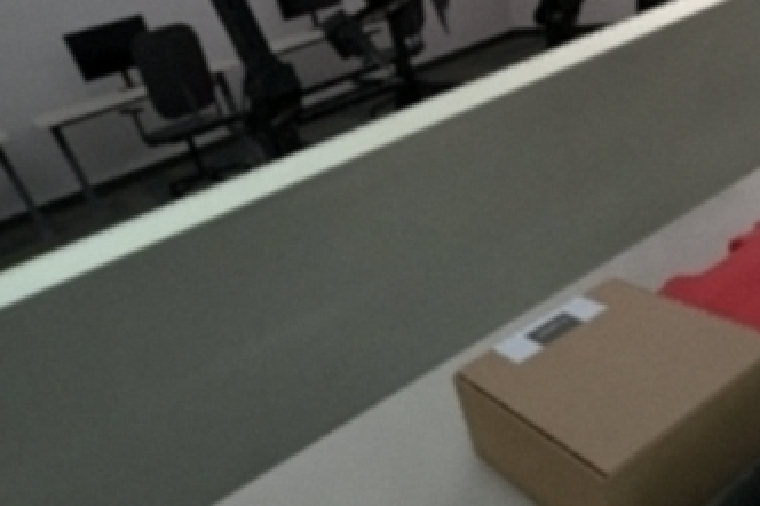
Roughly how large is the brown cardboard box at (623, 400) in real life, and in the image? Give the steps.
Physical size ≈ 26.1 cm
Edge pixels: (520, 489), (722, 316)
Apparent size = √((722 - 520)² + (489 - 316)²) = 266 px
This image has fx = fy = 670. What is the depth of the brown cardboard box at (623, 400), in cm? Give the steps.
Distance from the camera = focal length · physical size / apparent size = 670 · 26.1 / 266 = 65.7 cm
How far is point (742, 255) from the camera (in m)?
0.829
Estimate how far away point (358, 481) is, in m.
0.742
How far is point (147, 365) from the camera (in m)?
0.268
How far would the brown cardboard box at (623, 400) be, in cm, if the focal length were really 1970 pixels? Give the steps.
Distance from the camera = focal length · physical size / apparent size = 1970 · 26.1 / 266 = 193.3 cm
